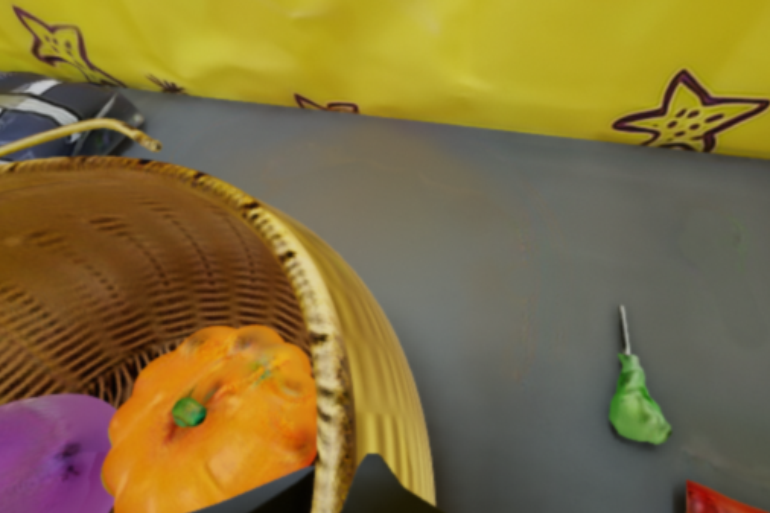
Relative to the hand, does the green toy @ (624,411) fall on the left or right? right
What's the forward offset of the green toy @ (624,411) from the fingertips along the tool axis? around 11.8 centimeters
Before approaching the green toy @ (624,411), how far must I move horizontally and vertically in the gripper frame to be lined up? 12.6 centimeters to the right, 3.4 centimeters down
